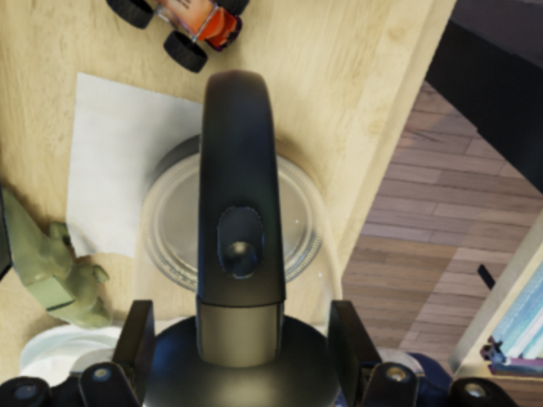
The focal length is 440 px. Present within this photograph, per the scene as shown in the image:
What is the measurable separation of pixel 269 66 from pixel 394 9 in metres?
0.088

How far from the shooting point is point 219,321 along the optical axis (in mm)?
195

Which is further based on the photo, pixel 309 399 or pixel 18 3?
pixel 18 3

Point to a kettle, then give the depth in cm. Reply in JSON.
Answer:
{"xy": [229, 366], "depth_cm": 20.5}

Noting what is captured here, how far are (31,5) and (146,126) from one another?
4.18 inches

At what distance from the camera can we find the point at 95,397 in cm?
10.3

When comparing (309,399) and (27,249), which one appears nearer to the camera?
(309,399)

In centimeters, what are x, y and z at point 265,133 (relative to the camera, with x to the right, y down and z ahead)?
(-0.3, -3.2, 20.9)

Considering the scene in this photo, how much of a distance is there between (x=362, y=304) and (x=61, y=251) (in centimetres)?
156.3

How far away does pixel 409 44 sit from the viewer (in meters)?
0.330

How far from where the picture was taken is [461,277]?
1745mm

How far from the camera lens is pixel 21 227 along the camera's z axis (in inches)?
13.46

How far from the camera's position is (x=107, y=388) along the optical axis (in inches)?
4.18

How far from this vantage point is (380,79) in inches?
13.43

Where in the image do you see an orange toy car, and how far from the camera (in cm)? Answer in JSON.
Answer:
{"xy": [193, 8], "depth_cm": 28.2}

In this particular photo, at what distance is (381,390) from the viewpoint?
0.113 m

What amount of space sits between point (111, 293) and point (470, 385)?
384mm

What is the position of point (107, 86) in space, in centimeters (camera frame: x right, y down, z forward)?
(-12.0, -8.4, 32.0)

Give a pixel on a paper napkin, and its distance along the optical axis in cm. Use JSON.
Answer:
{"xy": [117, 113], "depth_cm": 33.0}
